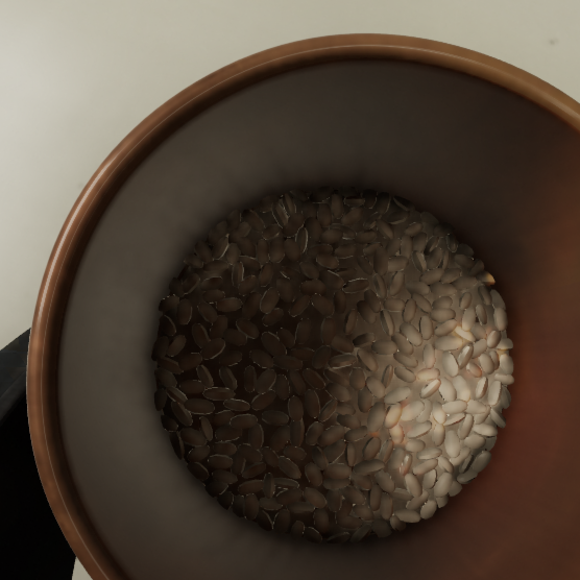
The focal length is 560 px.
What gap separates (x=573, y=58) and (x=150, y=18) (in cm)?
12.4

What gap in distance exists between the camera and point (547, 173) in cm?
6.2

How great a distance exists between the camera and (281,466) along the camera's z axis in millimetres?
90

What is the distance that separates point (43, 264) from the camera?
130mm

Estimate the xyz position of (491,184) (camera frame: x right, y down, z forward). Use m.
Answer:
(0.029, -0.014, 0.076)

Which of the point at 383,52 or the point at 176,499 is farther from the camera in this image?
the point at 176,499

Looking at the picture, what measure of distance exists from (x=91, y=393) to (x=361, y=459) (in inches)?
2.01

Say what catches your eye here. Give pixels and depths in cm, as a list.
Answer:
- brown cup [353,361]: 8.9 cm

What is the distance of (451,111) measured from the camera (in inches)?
2.36

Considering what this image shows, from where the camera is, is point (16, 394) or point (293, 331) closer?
point (16, 394)

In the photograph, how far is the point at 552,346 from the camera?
84 millimetres

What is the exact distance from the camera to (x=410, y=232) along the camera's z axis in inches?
3.84

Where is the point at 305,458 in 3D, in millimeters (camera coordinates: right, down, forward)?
(2, 29, 92)

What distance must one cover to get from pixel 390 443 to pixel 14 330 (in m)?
0.093

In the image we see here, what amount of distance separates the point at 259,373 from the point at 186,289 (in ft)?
0.062

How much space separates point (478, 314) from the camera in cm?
9.7

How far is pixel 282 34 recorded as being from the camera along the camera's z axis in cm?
13.7

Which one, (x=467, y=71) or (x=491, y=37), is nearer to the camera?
(x=467, y=71)
